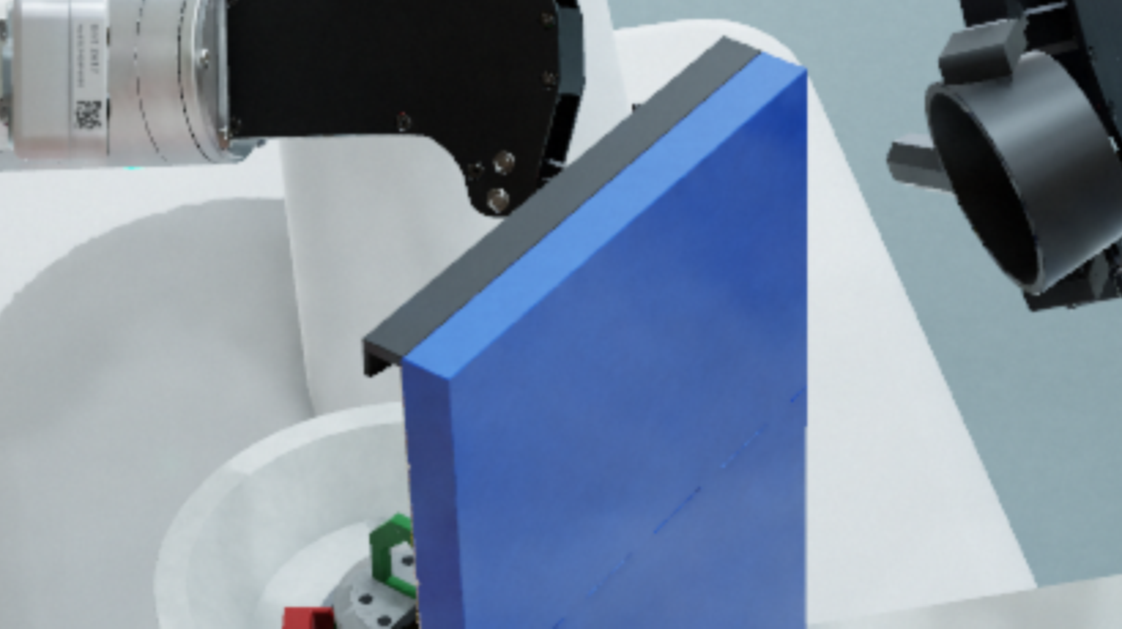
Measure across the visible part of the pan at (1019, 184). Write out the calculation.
Physical span ≈ 6.0 cm
Edge pixels: (933, 83), (1113, 241)
Apparent span = √((1113 - 933)² + (241 - 83)²) = 240 px
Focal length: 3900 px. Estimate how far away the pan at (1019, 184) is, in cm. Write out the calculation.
Depth = focal length · physical span / apparent span = 3900 · 6.0 / 240 = 97.5 cm
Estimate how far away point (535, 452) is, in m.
0.91
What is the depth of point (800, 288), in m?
0.99
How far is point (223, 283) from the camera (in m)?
1.94
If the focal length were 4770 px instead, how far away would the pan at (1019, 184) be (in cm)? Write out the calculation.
Depth = focal length · physical span / apparent span = 4770 · 6.0 / 240 = 119.2 cm
